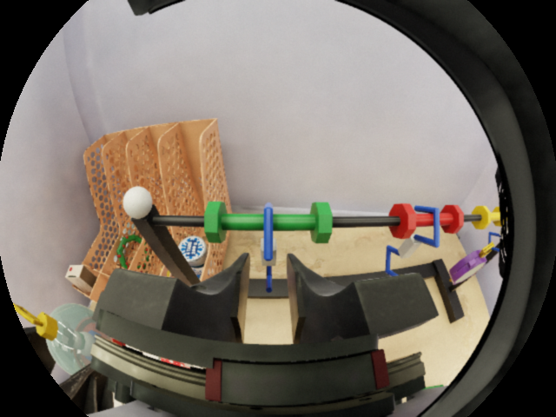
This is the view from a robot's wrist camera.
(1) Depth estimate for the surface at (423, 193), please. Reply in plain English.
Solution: Depth: 0.492 m.
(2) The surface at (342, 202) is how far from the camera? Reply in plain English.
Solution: Approximately 0.541 m.
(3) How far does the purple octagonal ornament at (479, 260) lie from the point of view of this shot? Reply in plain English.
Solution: Approximately 0.198 m.
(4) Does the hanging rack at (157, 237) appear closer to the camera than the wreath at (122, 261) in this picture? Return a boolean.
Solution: True
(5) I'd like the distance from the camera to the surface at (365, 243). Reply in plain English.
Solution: Approximately 0.467 m.
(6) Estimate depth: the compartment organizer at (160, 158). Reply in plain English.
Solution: The depth is 0.276 m.
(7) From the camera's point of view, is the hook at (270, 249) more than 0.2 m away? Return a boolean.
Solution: False
